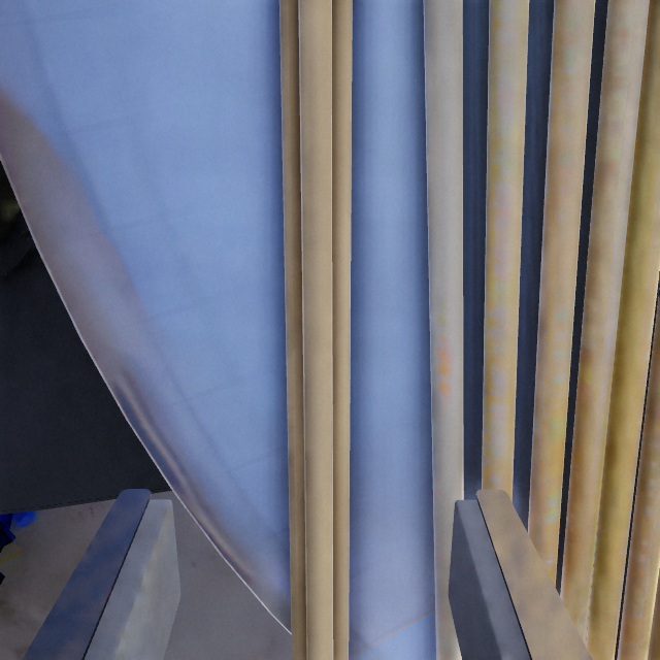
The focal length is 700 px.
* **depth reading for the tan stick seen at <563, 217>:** 19 centimetres.
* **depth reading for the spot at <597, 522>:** 22 centimetres.
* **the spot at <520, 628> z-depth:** 8 centimetres.
